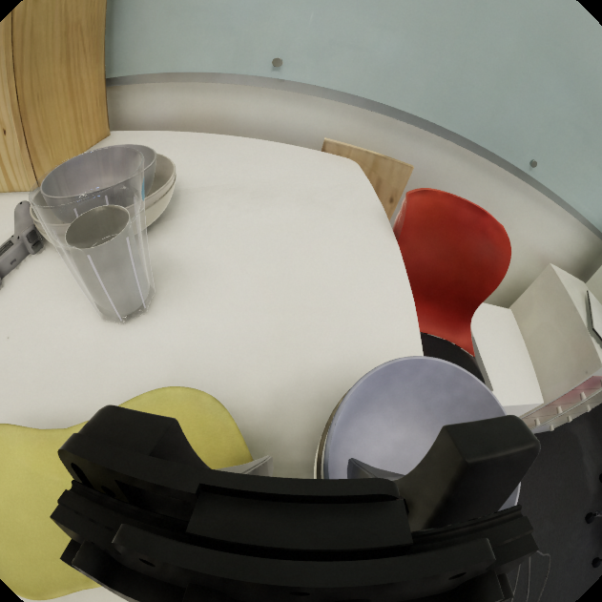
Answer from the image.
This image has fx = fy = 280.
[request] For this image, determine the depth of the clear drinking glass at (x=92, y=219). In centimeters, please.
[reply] 14.1cm
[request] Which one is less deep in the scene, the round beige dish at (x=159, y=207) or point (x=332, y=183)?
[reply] the round beige dish at (x=159, y=207)
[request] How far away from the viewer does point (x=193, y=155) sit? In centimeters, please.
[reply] 49.3cm
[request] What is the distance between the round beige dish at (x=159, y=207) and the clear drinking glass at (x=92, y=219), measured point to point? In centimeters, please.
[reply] 18.4cm
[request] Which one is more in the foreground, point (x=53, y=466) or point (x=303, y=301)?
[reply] point (x=53, y=466)
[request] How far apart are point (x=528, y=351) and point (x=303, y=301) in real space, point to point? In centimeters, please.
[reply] 95.3cm
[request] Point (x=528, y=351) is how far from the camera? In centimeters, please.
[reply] 77.0cm
